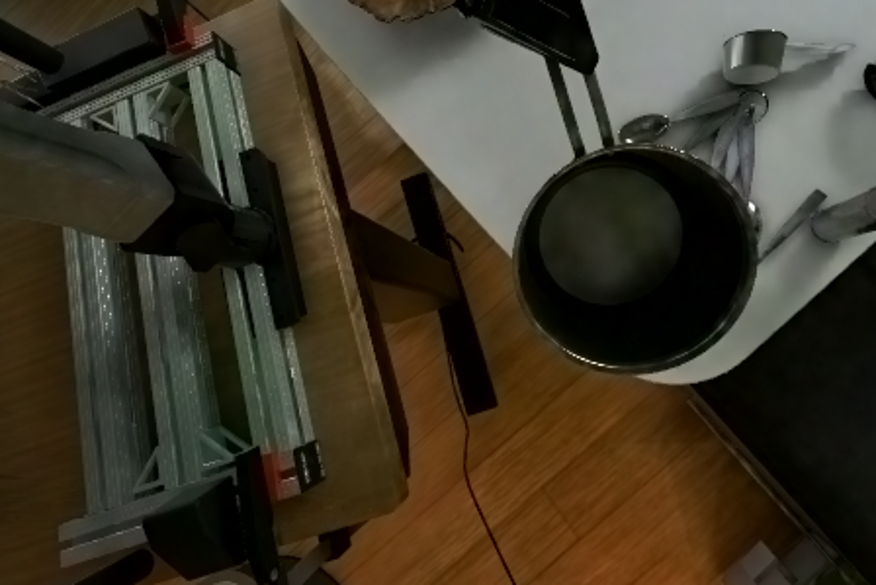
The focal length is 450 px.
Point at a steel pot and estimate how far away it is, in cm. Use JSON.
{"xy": [659, 263], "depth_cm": 41.8}
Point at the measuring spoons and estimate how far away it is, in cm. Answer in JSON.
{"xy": [734, 141], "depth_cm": 44.1}
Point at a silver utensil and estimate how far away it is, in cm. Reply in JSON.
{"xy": [744, 59], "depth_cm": 41.4}
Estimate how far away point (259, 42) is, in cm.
54.9
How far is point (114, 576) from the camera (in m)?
0.401
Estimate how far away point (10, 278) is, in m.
0.549
